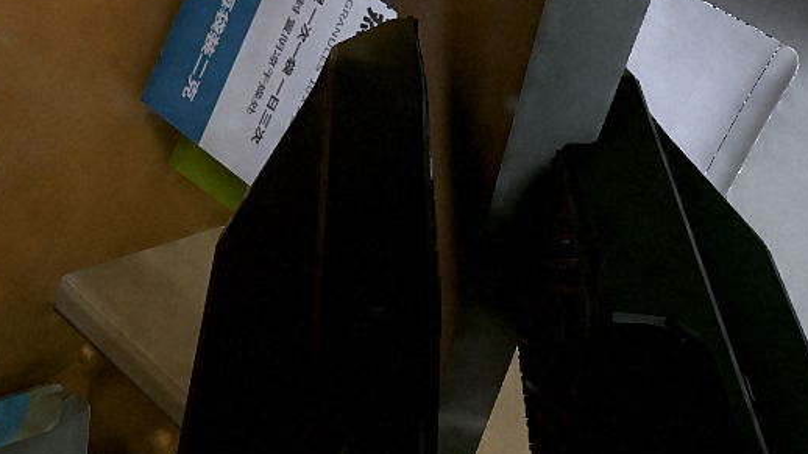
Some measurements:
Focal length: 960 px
**How far left/right must the TCP travel to sit in line with the blue packet at (16,409) in centimetres? Answer in JSON. Positive means right.**
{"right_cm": -13.2}

**how far forward along the gripper's pointing direction is the blue packet at (16,409) relative to the finger tips
Answer in centimetres. Answer in JSON.**
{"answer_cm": 11.1}

